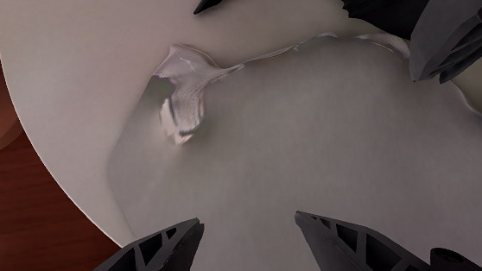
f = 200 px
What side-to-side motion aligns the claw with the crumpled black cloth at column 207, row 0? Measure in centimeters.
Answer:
4.0cm to the left
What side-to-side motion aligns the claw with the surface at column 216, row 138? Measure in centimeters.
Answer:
2.6cm to the left
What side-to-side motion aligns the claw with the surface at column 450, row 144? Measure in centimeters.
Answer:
17.5cm to the right
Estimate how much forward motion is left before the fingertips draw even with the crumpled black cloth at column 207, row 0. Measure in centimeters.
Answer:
11.2cm
